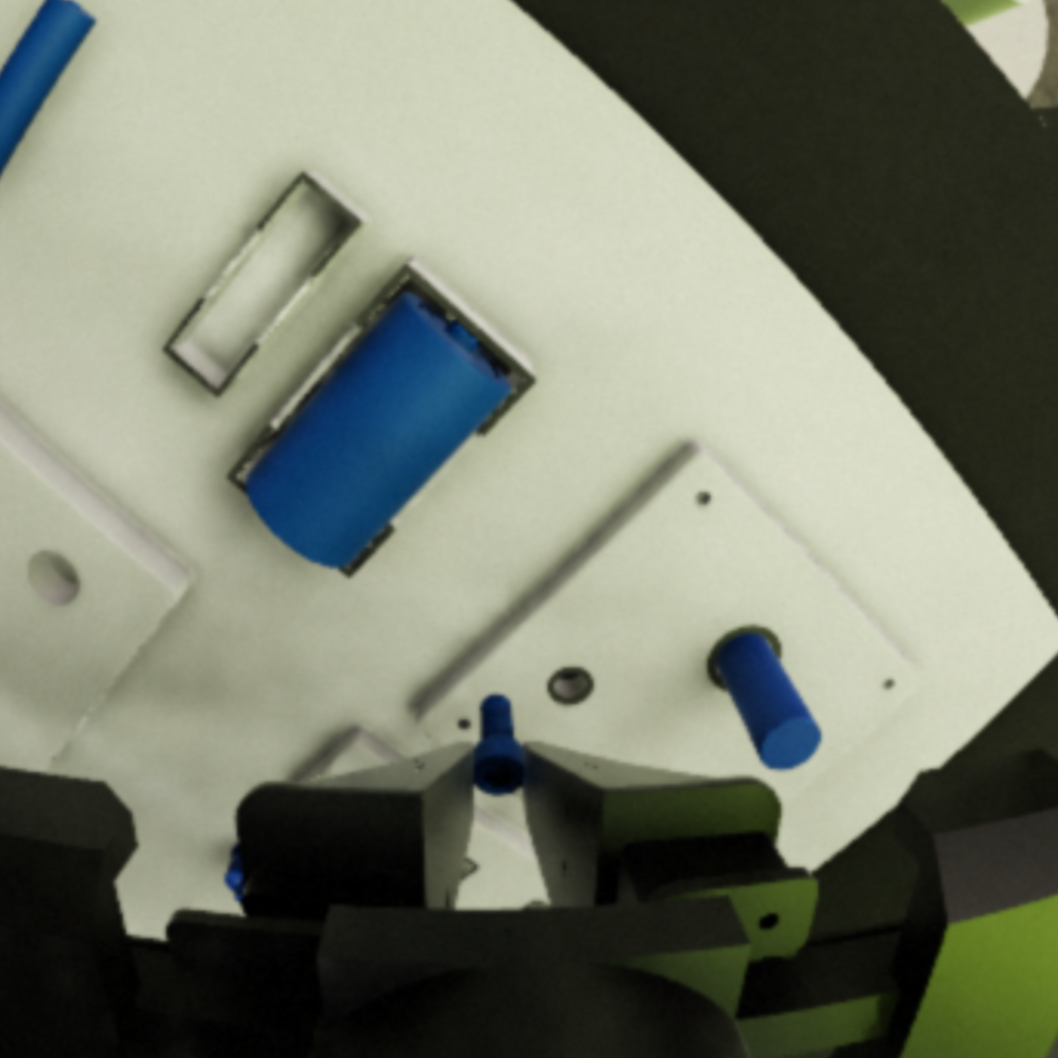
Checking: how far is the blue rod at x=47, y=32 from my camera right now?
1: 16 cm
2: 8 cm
1
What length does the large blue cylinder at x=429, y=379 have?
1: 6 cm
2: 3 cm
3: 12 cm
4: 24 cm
1
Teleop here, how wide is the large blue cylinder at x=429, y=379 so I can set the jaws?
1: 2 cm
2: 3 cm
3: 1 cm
2
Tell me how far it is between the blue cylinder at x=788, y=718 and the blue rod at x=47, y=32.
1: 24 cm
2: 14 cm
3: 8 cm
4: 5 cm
1
